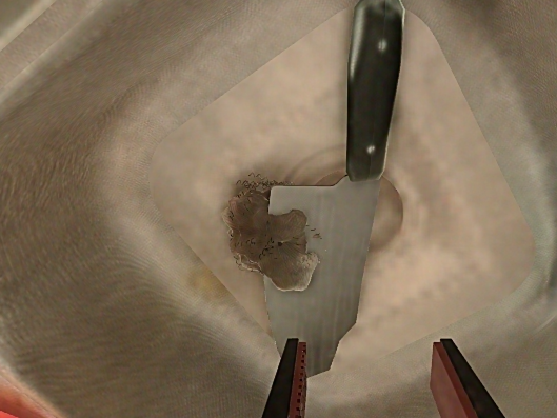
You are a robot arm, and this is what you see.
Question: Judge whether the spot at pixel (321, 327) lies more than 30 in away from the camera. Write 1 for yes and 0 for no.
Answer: 0

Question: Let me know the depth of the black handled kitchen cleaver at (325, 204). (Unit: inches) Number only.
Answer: 13.3

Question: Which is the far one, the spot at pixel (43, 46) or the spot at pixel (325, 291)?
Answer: spot at pixel (325, 291)

